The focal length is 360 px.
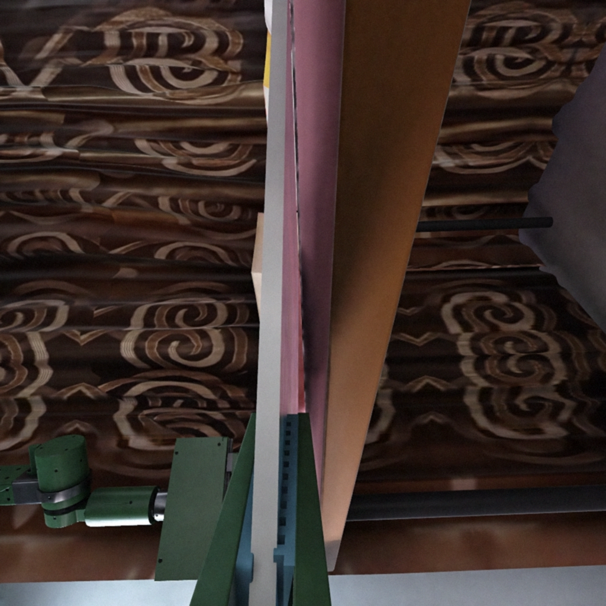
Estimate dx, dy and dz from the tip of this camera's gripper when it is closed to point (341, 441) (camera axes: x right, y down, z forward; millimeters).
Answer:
(26, 24, 67)

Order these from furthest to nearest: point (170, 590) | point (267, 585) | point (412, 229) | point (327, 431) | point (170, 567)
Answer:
point (170, 590) > point (170, 567) > point (327, 431) > point (412, 229) > point (267, 585)

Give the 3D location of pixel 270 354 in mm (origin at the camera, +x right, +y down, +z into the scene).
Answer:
(-7, 11, 78)

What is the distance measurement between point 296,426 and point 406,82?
0.285ft

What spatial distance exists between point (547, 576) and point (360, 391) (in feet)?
2.62

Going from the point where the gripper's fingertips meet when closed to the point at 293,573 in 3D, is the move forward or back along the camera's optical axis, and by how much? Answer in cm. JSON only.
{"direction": "back", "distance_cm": 4.9}

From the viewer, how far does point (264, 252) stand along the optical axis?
0.09m

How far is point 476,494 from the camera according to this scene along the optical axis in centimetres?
46.0

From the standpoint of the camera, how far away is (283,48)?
0.11m

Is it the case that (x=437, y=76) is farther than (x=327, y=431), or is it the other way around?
(x=327, y=431)

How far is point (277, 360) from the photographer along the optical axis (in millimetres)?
78

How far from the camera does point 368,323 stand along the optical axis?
115mm

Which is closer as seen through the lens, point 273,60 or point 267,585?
point 267,585

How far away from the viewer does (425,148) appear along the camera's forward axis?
7.6 cm

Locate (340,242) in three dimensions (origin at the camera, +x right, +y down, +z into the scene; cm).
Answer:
(1.0, -1.6, 9.2)

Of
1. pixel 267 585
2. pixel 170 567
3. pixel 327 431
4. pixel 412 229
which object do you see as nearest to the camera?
pixel 267 585

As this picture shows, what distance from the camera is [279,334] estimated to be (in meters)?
0.08

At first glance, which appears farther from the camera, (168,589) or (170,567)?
(168,589)

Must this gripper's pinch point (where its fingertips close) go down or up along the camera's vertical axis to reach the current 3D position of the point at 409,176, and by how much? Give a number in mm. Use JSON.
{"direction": "up", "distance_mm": 73}

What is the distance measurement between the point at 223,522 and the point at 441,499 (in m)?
0.48

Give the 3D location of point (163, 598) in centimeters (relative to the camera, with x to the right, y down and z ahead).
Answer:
(-24.9, 52.6, 63.4)

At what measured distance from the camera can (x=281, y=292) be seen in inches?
3.29

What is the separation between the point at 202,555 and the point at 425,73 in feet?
1.64

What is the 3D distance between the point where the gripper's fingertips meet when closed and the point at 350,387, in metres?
0.04

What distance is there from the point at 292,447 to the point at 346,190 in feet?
0.22

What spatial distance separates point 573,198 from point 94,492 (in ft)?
3.76

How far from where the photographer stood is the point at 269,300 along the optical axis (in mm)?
82
